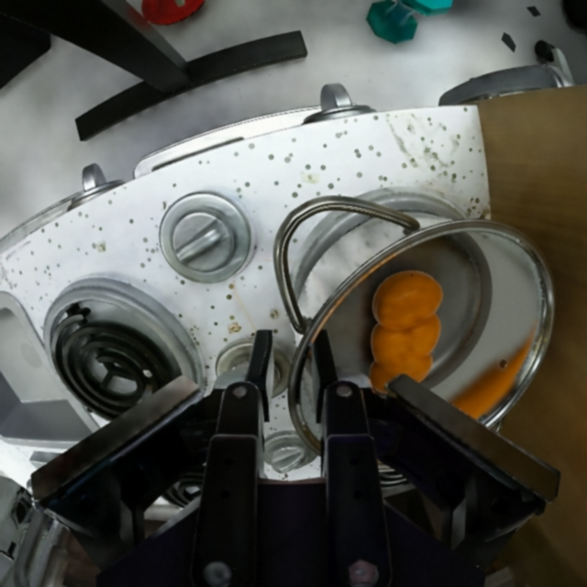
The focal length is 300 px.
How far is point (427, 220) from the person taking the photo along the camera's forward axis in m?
0.108

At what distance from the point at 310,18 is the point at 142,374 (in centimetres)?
79.8

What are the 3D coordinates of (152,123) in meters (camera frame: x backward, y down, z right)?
(-0.600, -0.414, -0.343)

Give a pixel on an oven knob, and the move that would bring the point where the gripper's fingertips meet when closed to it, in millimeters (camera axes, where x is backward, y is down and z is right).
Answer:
[338,101], offset (-28, -145, 29)

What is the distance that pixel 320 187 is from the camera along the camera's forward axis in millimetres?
157

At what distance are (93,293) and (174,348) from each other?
0.209 feet

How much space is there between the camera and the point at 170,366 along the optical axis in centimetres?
18.5

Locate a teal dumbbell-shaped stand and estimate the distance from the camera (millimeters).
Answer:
[386, 18], 487 millimeters

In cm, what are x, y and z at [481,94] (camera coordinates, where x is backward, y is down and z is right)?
(-17.0, -15.7, 14.8)

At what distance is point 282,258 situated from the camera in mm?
90

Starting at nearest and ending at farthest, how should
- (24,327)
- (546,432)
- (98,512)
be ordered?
(98,512)
(546,432)
(24,327)

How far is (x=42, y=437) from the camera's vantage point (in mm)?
244

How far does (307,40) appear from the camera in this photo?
1.769ft

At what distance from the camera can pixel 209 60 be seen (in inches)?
20.51

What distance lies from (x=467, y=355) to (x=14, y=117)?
1.169 m

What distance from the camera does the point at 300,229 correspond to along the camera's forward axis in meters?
0.166

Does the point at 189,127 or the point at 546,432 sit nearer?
the point at 546,432

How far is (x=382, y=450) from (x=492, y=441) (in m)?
0.037

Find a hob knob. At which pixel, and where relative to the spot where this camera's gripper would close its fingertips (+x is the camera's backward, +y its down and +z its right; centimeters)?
(205,233), offset (-0.8, -5.3, -4.3)

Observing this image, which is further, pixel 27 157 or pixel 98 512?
pixel 27 157
